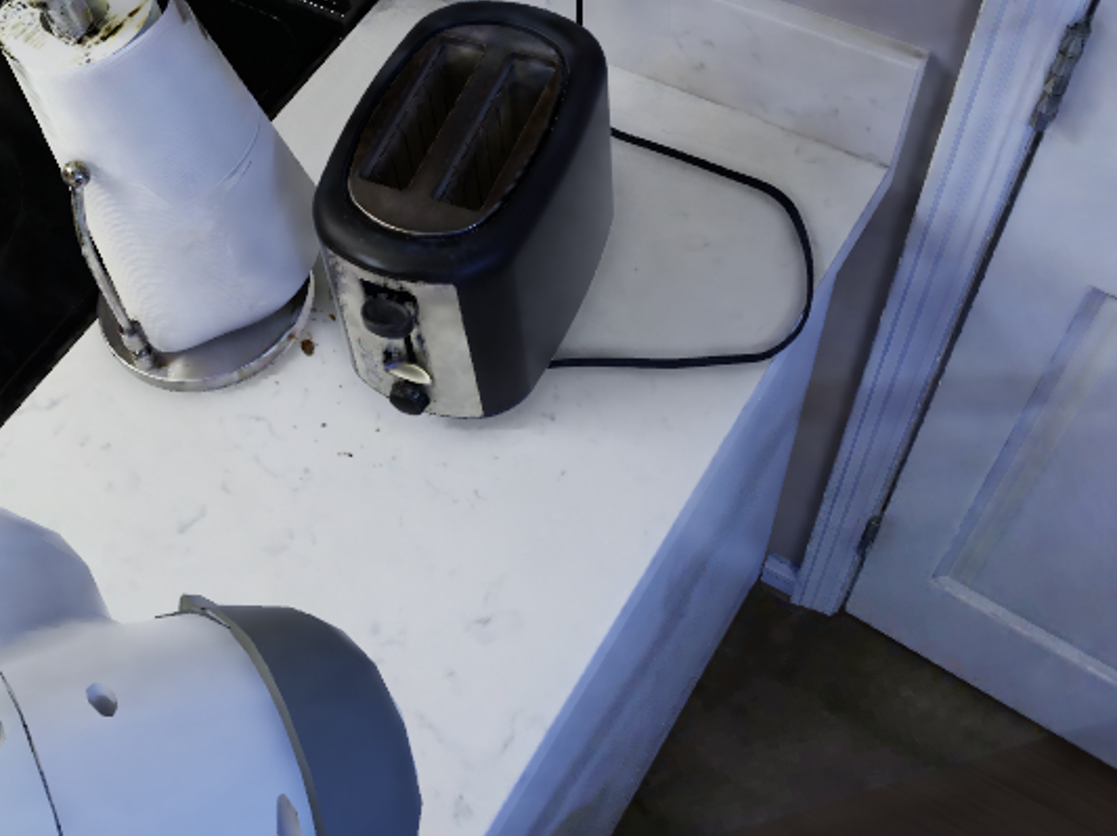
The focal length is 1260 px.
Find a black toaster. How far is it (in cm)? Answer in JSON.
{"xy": [449, 246], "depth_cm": 77.8}
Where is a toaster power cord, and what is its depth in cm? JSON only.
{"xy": [669, 151], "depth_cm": 103.4}
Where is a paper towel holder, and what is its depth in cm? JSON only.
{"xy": [137, 355], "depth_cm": 95.9}
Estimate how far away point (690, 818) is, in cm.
165.7
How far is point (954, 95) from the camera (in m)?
0.917
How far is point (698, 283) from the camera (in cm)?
97.4
